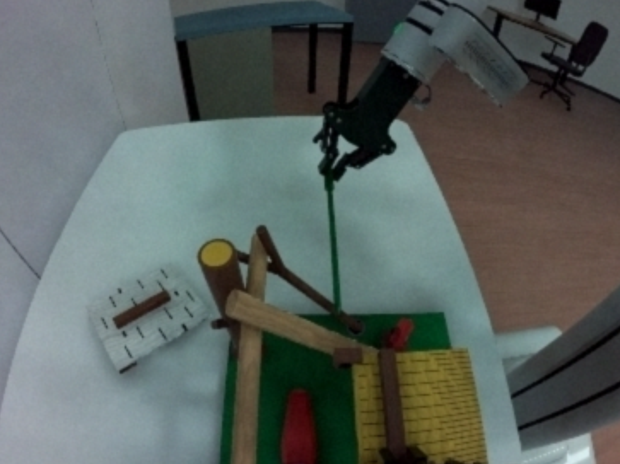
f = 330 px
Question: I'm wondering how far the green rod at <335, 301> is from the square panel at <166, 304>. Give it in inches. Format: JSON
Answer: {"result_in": 7.7}

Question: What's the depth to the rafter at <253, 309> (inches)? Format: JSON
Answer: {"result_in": 7.5}

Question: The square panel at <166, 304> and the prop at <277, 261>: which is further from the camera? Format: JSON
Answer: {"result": "square panel"}

